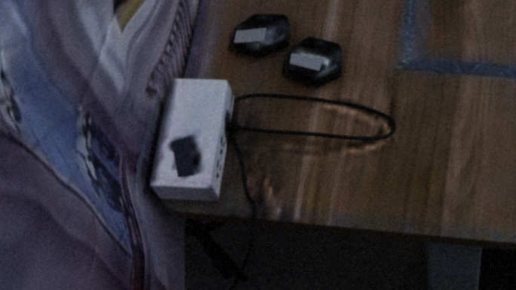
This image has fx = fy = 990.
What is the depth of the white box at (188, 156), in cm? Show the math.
Physical span ≈ 14.5 cm
Edge pixels: (182, 199), (201, 79)
Span in the image = sqrt((201 - 182)^2 + (199 - 79)^2) = 121 px
Distance = focal length * physical span / span in the image = 990 * 14.5 / 121 = 118.6 cm
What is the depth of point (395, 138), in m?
1.184
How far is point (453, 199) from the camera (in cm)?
114.4
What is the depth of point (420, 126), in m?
1.188
